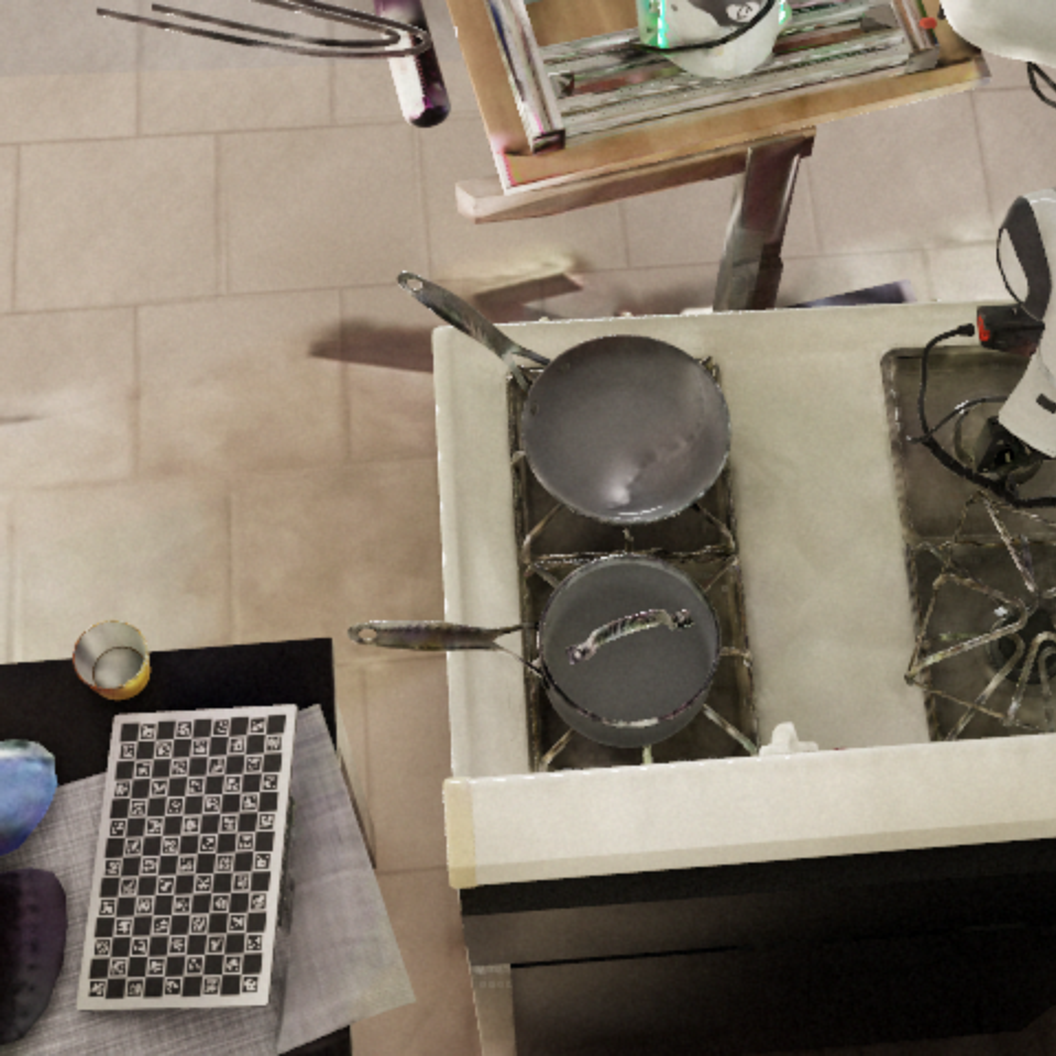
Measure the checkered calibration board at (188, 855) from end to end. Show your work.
Physical size ~ 29.8 cm
Endpoints: (181, 1007), (196, 710)
Apparent size = sqrt((196 - 181)**2 + (1007 - 710)**2) = 297 px
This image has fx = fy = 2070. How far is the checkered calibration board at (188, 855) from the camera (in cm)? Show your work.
Distance from the camera = focal length * physical size / apparent size = 2070 * 29.8 / 297 = 207.7 cm
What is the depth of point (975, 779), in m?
1.722
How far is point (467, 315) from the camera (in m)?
2.039
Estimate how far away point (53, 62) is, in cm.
330.8
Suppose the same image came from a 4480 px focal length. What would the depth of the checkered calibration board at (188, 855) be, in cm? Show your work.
Distance from the camera = focal length * physical size / apparent size = 4480 * 29.8 / 297 = 449.5 cm
